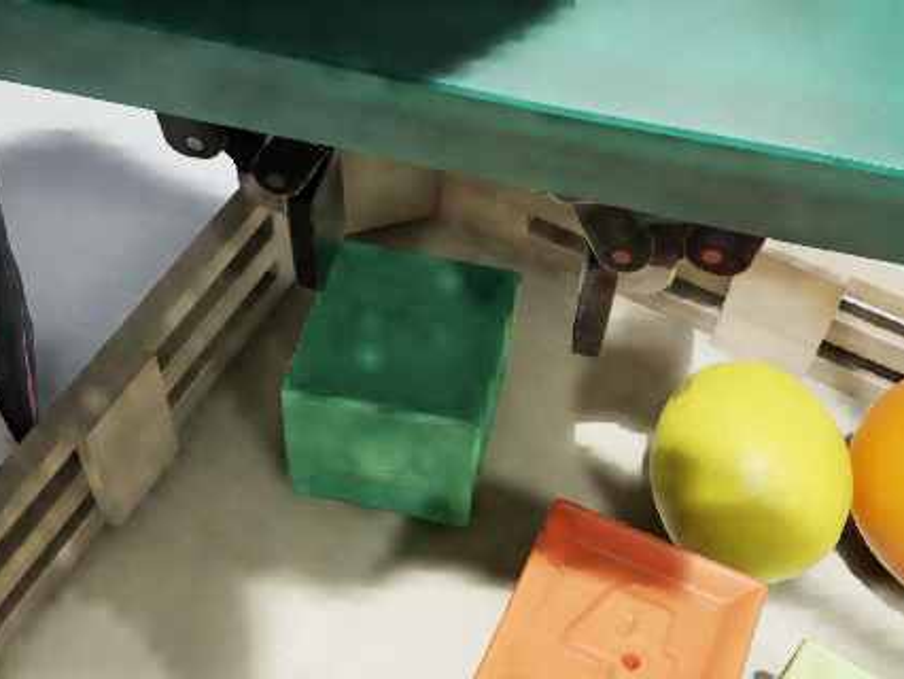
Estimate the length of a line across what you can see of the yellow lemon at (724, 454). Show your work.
Physical size ~ 5.3 cm
Edge pixels: (656, 426), (850, 508)
Size in pixels = sqrt((850 - 656)**2 + (508 - 426)**2) = 211 px
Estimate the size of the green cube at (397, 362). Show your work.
Physical size ~ 7.4 cm
Edge pixels: (367, 506), (420, 254)
Size in pixels = sqrt((420 - 367)**2 + (506 - 254)**2) = 258 px
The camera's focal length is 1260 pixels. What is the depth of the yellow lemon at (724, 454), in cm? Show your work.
Depth = focal length * physical size / size in pixels = 1260 * 5.3 / 211 = 31.6 cm
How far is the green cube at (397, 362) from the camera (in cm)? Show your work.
Depth = focal length * physical size / size in pixels = 1260 * 7.4 / 258 = 36.1 cm
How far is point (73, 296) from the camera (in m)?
0.414
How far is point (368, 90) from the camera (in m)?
0.123
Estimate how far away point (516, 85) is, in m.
0.118
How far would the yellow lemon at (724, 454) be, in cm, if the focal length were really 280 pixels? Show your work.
Depth = focal length * physical size / size in pixels = 280 * 5.3 / 211 = 7.0 cm
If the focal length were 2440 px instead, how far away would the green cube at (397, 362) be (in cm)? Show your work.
Depth = focal length * physical size / size in pixels = 2440 * 7.4 / 258 = 70.0 cm
